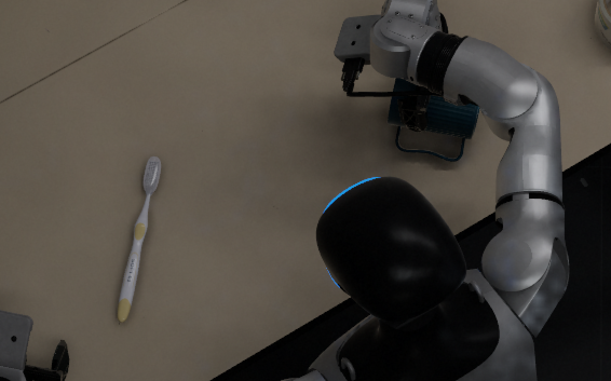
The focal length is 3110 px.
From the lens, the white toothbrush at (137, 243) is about 3.31 meters away.
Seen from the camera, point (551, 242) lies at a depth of 2.99 meters.
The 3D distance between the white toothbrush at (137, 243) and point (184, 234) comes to 0.05 meters.
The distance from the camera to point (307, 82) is 3.40 meters.
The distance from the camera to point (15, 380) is 3.13 meters.
